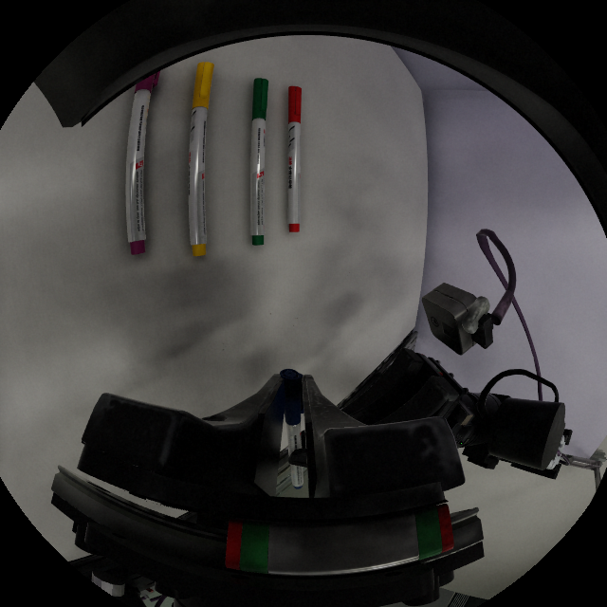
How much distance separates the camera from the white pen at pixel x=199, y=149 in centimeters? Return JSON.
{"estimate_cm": 12}
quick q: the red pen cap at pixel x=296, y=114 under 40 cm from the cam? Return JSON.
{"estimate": true}
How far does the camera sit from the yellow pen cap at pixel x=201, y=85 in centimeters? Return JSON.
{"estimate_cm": 10}
